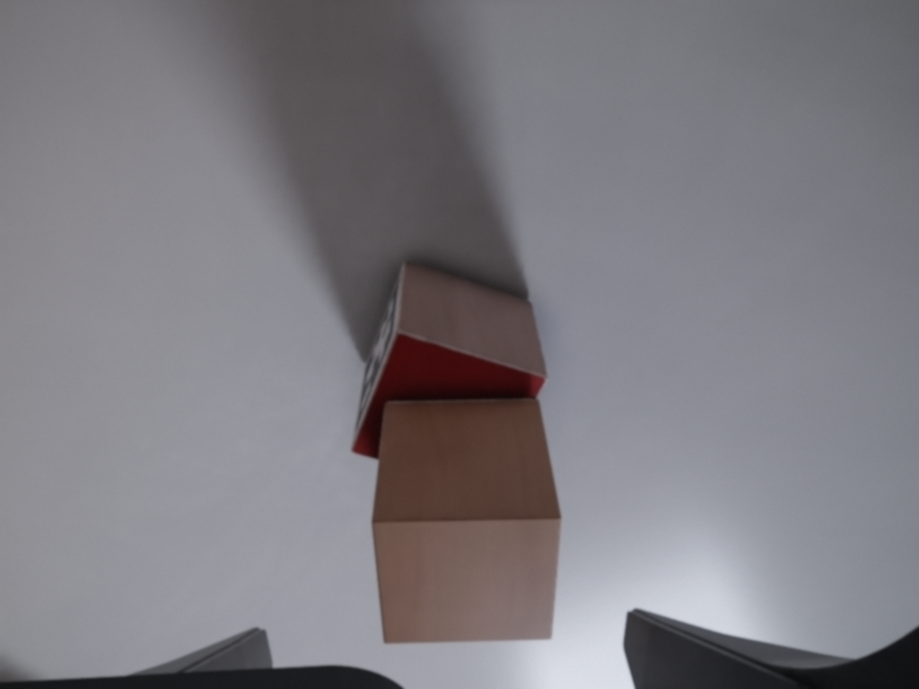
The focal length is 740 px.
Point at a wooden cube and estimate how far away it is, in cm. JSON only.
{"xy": [445, 493], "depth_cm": 15.5}
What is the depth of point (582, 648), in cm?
30.4
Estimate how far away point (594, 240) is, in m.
0.21
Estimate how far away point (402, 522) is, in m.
0.15
